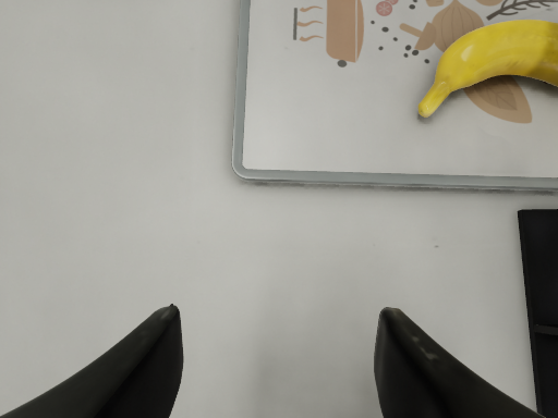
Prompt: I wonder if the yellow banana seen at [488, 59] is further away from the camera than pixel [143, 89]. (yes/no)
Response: No.

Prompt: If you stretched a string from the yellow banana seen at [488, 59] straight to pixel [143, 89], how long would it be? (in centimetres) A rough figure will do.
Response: Looks like 24 cm.

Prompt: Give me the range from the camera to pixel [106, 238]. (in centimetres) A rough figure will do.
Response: About 29 cm from the camera.

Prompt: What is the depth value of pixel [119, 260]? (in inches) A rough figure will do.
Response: Its depth is about 11 in.

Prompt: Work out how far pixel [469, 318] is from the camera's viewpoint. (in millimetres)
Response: 279 mm, roughly.

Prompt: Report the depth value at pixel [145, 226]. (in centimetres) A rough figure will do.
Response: Looks like 29 cm.

